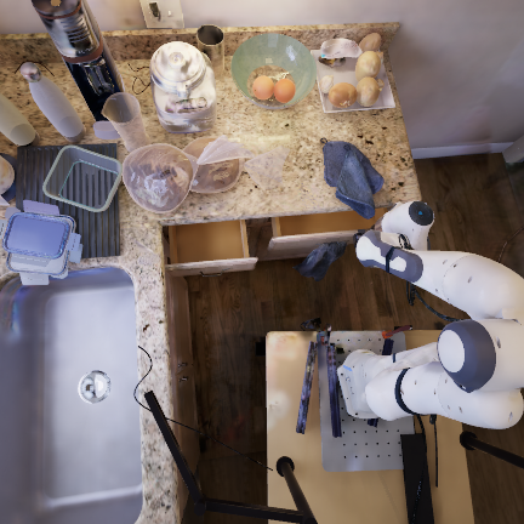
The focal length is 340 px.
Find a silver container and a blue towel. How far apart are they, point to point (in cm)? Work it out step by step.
Silver container: at (177, 100), depth ~ 107.9 cm
Blue towel: at (354, 197), depth ~ 115.5 cm
Gap in the image plane ~ 64.9 cm
Depth gap = 115.5 - 107.9 = 7.6 cm
Total distance = sqrt(gap in the image plane**2 + depth gap**2) = sqrt(64.9**2 + 7.6**2) = 65.3 cm
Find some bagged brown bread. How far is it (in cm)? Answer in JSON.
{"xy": [143, 174], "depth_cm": 103.6}
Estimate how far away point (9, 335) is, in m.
1.089
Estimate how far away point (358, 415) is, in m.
1.142
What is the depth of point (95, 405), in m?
1.200
